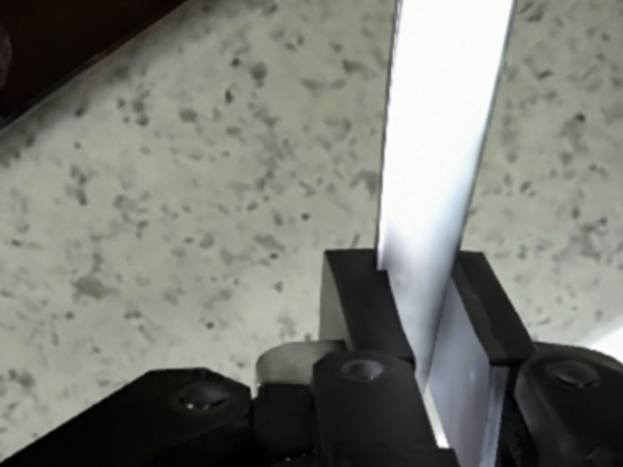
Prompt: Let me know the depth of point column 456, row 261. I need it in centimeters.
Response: Point column 456, row 261 sits about 15.8 centimeters away.

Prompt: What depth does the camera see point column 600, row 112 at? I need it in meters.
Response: It's roughly 0.306 meters from the lens.

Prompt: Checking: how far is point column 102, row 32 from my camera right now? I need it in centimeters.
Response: Point column 102, row 32 sits about 112.8 centimeters away.

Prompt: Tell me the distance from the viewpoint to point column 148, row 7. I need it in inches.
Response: I'd estimate 44.3 inches.

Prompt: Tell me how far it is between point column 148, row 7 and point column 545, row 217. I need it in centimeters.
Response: Best guess: 87.3 centimeters.

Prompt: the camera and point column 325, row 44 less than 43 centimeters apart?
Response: yes

